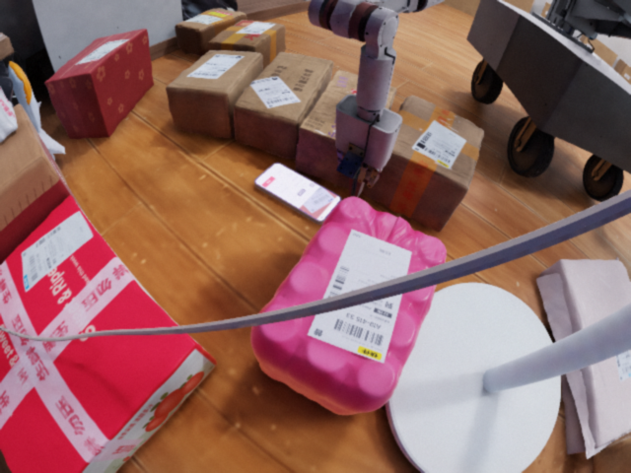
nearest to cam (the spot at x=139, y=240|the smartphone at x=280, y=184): The spot at x=139, y=240.
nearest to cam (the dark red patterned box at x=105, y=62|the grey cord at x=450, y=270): The grey cord.
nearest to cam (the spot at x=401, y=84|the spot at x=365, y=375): The spot at x=365, y=375.
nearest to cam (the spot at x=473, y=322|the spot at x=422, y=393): The spot at x=422, y=393.
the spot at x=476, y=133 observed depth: 557 mm.
